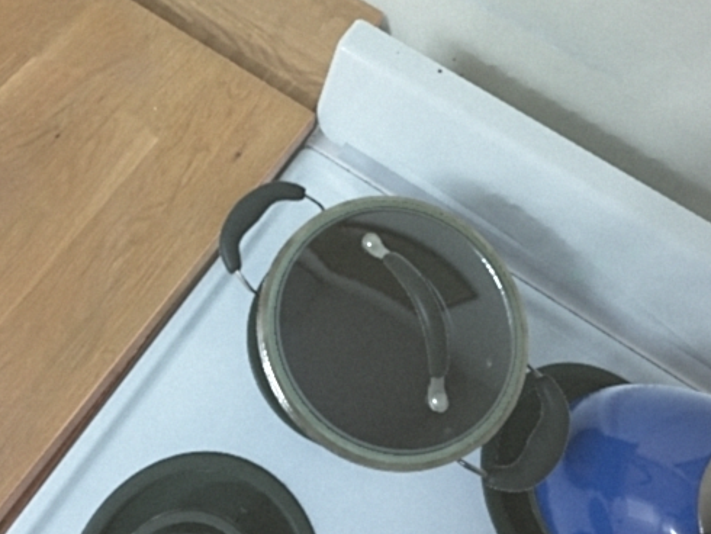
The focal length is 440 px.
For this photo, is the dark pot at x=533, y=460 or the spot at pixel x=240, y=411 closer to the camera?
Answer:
The dark pot at x=533, y=460.
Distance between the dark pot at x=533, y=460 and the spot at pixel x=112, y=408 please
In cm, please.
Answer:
30.6 cm.
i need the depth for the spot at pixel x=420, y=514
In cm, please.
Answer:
37.4 cm.
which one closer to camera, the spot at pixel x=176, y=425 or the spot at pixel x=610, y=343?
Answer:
The spot at pixel x=176, y=425.
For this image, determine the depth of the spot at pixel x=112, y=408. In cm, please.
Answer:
32.9 cm.
